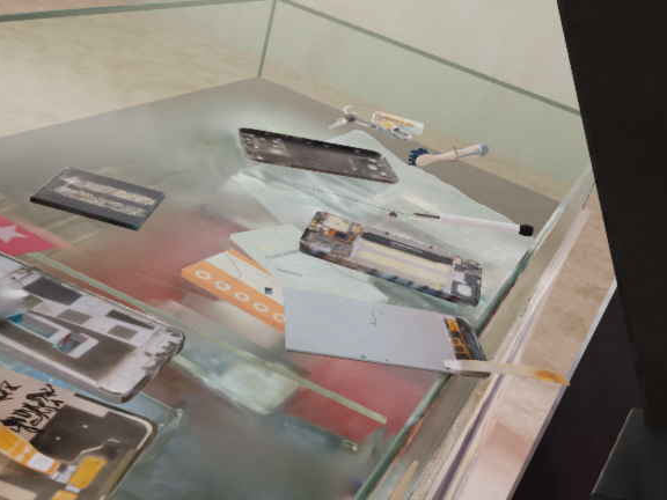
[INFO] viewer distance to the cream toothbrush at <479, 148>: 0.844 m
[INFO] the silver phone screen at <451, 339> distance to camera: 0.499 m
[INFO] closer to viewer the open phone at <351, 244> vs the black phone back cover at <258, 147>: The open phone
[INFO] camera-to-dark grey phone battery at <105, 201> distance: 0.540 m
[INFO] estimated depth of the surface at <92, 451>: 0.343 m
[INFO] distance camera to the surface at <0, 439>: 0.328 m
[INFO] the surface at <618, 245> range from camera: 0.200 m
